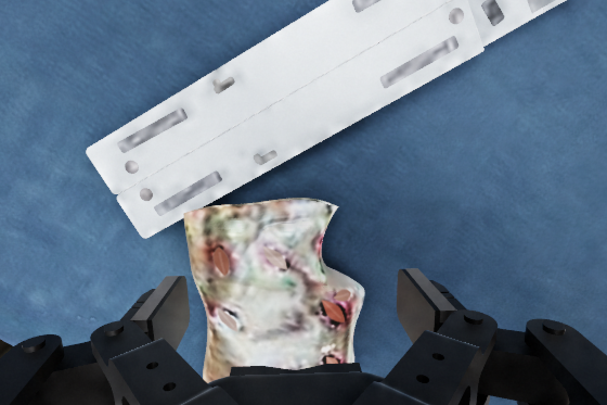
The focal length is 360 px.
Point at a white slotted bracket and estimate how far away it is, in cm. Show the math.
Location: (266, 102)
Opposite edges: (315, 8), (377, 109)
Size in the image = sqrt((377 - 315)^2 + (109 - 8)^2) = 119 px
Real size: about 5.9 cm
Depth = focal length * real size / size in the image = 360 * 5.9 / 119 = 17.8 cm
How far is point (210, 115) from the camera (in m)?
0.194
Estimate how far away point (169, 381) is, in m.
0.073
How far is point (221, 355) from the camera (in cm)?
21.8
